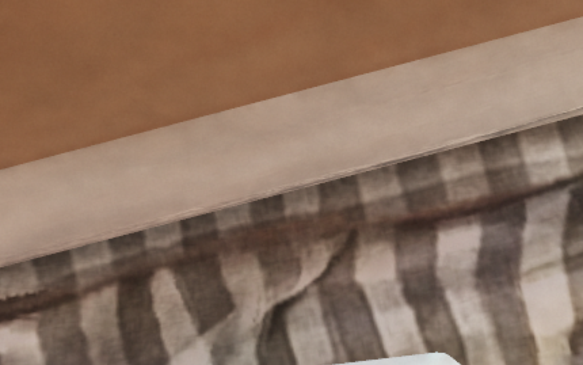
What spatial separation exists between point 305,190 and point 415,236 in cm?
3.0

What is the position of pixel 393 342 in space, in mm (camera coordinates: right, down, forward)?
(24, 37, 178)

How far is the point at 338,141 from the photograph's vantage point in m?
0.15

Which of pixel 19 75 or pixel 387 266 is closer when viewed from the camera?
pixel 19 75

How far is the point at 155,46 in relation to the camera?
0.10 metres

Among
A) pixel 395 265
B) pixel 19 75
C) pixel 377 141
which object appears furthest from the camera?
pixel 395 265

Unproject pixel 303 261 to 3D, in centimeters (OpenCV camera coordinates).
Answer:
(0.3, 1.8, 18.0)

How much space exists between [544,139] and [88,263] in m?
0.11

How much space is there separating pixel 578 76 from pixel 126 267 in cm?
11.2

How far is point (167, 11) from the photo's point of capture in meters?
0.09

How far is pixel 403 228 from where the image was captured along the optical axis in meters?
0.17

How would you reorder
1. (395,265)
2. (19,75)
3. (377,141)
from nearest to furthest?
1. (19,75)
2. (377,141)
3. (395,265)

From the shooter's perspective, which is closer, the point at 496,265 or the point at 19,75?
the point at 19,75

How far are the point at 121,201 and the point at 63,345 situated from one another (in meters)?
0.05

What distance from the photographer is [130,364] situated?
6.93 inches

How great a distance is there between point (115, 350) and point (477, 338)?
0.08 m

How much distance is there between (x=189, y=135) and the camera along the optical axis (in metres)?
0.13

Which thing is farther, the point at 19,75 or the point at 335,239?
the point at 335,239

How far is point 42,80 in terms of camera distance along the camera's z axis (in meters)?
0.10

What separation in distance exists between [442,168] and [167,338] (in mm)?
74

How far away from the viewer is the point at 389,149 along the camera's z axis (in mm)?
160

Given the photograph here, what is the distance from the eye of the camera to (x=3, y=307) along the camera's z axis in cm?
18.2

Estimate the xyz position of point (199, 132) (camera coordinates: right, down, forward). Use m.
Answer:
(-0.015, -0.008, 0.126)
